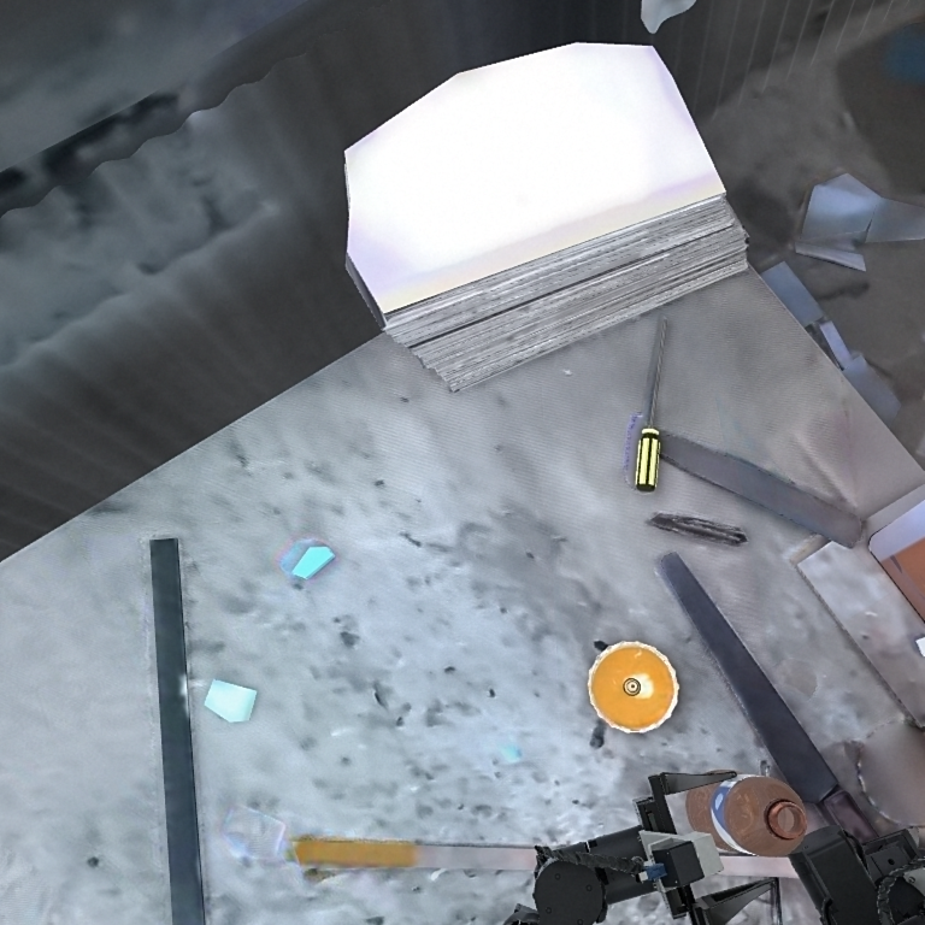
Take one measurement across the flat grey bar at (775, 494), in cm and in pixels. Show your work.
Actual size ≈ 26.0 cm
Endpoints: (660, 437), (863, 537)
Apparent size = √((863 - 660)² + (537 - 437)²) = 226 px
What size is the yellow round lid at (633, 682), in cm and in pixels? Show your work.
Actual size ≈ 10.1 cm
Endpoints: (630, 732), (636, 641)
Apparent size = √((636 - 630)² + (732 - 641)²) = 91 px
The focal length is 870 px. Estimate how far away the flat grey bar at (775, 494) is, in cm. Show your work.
Distance from the camera = focal length · actual size / apparent size = 870 · 26.0 / 226 = 100.1 cm
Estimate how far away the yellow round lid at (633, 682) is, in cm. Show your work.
Distance from the camera = focal length · actual size / apparent size = 870 · 10.1 / 91 = 96.6 cm
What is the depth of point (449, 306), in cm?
100.4
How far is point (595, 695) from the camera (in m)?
1.007
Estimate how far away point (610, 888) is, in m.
0.784
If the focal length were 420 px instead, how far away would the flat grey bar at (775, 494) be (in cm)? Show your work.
Distance from the camera = focal length · actual size / apparent size = 420 · 26.0 / 226 = 48.3 cm
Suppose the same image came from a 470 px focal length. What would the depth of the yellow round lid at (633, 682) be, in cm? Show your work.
Distance from the camera = focal length · actual size / apparent size = 470 · 10.1 / 91 = 52.2 cm
